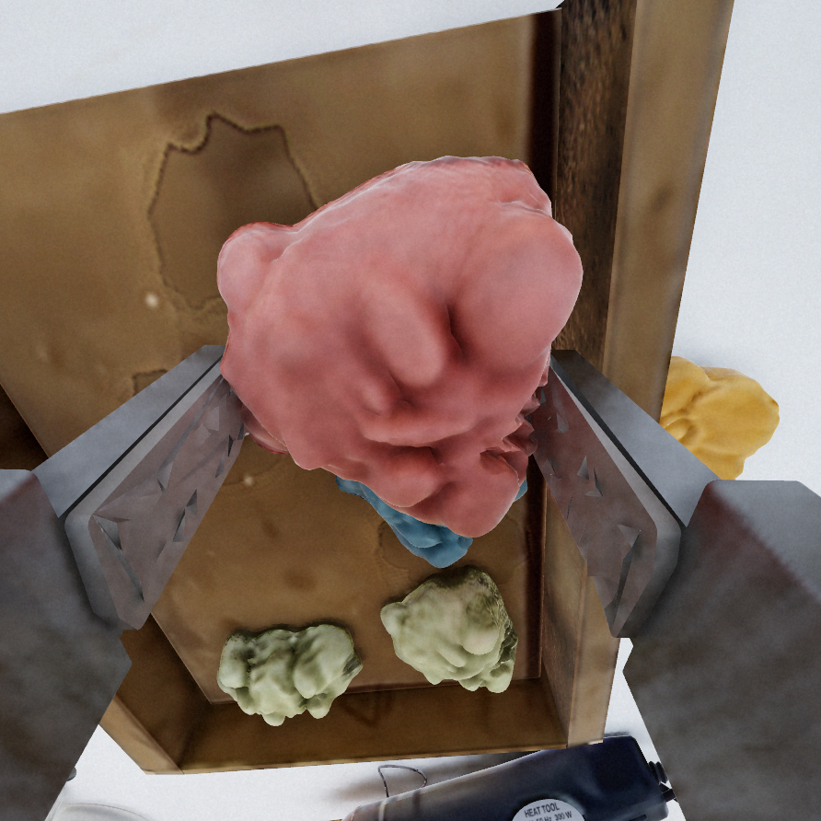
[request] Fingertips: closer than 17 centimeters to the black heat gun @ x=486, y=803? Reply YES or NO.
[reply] NO
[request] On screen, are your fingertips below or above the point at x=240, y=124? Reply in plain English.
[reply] In the 2D image, the fingertips are below the point at x=240, y=124.
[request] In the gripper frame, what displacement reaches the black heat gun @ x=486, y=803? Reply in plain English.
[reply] In the end effector's own frame, reaching the black heat gun @ x=486, y=803 takes a move of 5.2 centimeters right, 30.1 centimeters down and 4.6 centimeters forward.
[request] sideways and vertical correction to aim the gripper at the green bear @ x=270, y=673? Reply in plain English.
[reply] Needs 4.6 centimeters left and 12.6 centimeters down to point at the green bear @ x=270, y=673.
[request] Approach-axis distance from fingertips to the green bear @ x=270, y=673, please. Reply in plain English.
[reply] Still 2.4 centimeters.
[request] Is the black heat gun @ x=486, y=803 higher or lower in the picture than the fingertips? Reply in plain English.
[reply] In the picture, the black heat gun @ x=486, y=803 appears lower than the fingertips.
